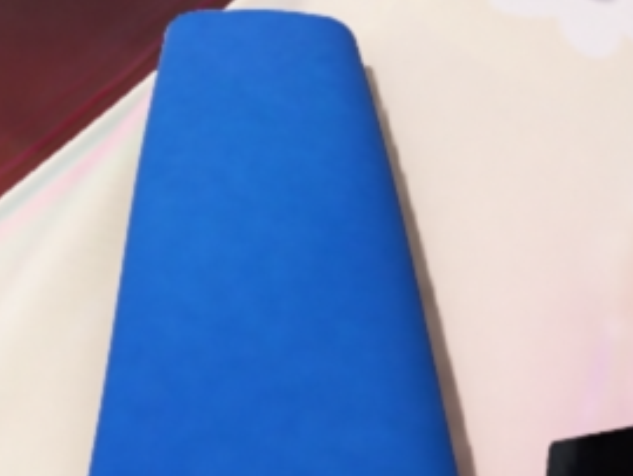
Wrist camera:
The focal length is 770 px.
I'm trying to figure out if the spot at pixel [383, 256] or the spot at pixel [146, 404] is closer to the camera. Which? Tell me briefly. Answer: The spot at pixel [146, 404] is the nearer one.
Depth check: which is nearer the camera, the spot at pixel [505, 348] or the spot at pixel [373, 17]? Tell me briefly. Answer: The spot at pixel [505, 348], it seems.
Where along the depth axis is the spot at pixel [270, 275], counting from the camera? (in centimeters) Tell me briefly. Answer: Maybe 16.7 centimetres.
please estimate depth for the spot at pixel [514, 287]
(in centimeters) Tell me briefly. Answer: Its depth is about 20.6 centimetres.
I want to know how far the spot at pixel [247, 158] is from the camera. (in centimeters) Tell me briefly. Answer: 19.3 centimetres.
